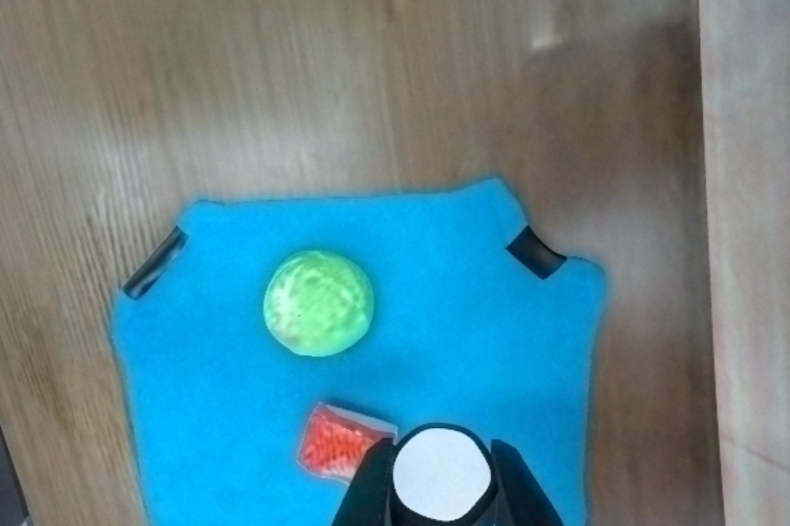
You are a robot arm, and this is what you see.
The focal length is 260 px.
* **horizontal and vertical fingertip correction for the light green cabbage near x=317, y=295:** Left by 0.06 m / up by 0.06 m.
* **range to the light green cabbage near x=317, y=295:** 0.13 m.
